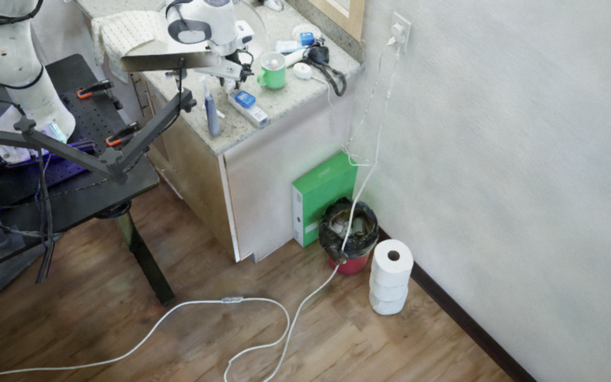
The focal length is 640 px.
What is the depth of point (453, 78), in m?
1.70
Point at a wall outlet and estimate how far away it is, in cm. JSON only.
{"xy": [407, 25], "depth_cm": 173.0}
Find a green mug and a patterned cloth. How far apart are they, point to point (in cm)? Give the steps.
Green mug: pixel (276, 76), depth ~ 188.1 cm
Patterned cloth: pixel (130, 32), depth ~ 203.7 cm
Gap across the image ~ 50.2 cm
Depth gap = 203.7 - 188.1 = 15.6 cm
Total distance = sqrt(gap across the image**2 + depth gap**2) = sqrt(50.2**2 + 15.6**2) = 52.6 cm
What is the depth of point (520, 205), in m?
1.76
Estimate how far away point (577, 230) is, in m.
1.63
